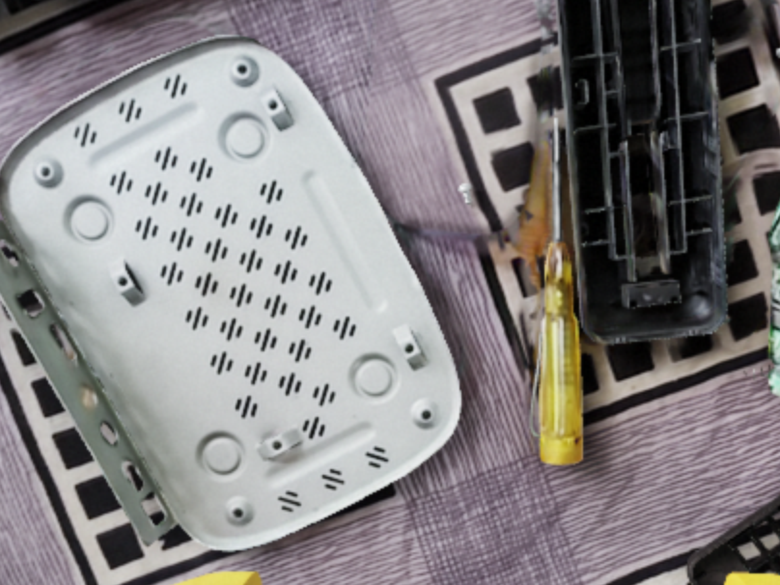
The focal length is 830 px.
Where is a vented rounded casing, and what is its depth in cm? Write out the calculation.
Position in the image: (222, 228)
Edges: (96, 87), (338, 511)
Size in pixels = sqrt((338 - 96)^2 + (511 - 87)^2) = 488 px
Physical size ≈ 17.5 cm
Distance = focal length * physical size / size in pixels = 830 * 17.5 / 488 = 29.8 cm
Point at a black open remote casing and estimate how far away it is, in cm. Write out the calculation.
Position in the image: (622, 56)
Edges: (557, 47), (714, 40)
Size in pixels = sqrt((714 - 557)^2 + (47 - 40)^2) = 157 px
Physical size ≈ 5.2 cm
Distance = focal length * physical size / size in pixels = 830 * 5.2 / 157 = 27.5 cm
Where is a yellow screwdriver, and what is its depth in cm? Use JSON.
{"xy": [560, 431], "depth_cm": 29.3}
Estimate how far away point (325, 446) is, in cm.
30.5
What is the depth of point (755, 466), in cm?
30.8
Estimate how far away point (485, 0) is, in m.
0.291
